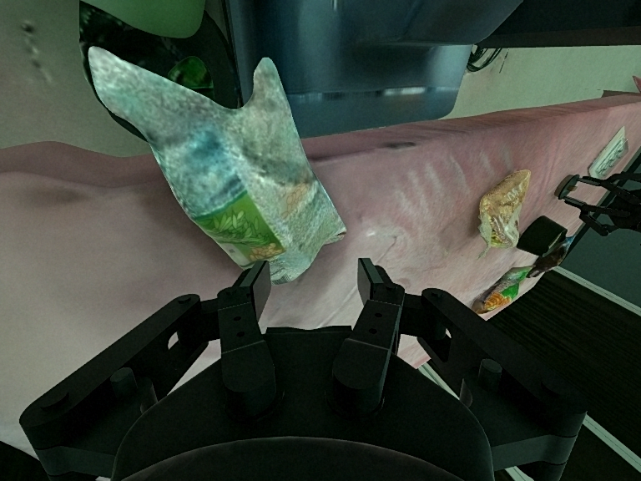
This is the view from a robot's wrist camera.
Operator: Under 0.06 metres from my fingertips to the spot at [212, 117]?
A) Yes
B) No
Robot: B
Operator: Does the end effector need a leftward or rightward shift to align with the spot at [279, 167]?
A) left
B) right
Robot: A
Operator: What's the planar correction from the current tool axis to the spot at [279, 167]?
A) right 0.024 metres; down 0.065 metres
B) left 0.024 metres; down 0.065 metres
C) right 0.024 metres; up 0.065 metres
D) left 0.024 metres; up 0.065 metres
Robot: D
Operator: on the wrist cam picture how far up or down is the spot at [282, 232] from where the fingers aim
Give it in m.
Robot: up 0.018 metres
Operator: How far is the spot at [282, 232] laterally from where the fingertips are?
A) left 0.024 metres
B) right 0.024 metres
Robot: A
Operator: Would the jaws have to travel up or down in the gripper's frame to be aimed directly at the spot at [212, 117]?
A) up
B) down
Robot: A
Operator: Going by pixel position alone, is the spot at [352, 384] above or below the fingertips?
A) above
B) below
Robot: B
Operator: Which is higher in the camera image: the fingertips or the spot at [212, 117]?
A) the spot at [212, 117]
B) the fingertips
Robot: A
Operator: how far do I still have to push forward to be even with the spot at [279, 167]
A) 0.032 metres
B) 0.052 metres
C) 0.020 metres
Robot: A
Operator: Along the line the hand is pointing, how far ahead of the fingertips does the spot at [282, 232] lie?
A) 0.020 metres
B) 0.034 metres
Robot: B
